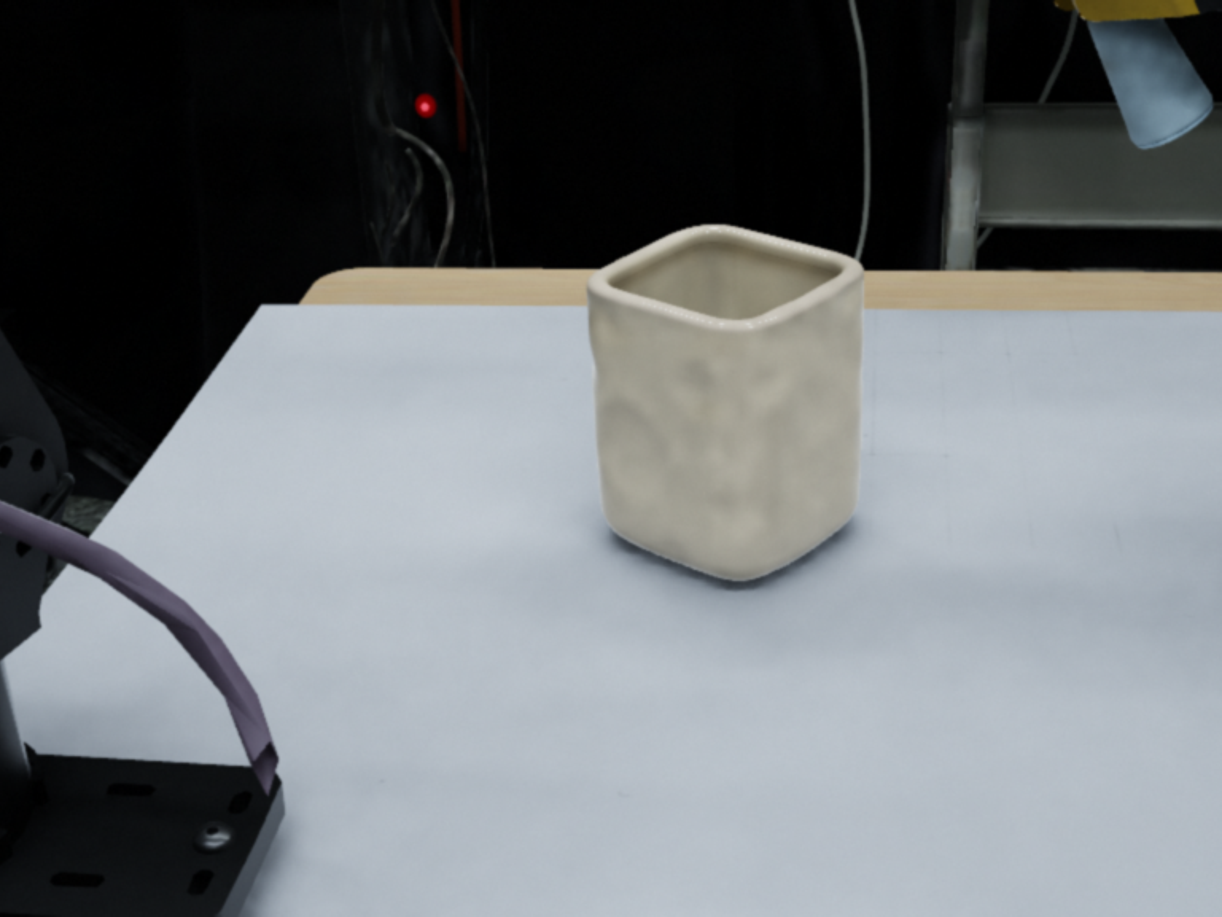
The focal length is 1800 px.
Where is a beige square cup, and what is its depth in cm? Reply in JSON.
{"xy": [780, 384], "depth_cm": 61.7}
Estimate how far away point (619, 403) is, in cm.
64.8
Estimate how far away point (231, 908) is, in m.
0.492
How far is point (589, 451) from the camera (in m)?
0.758
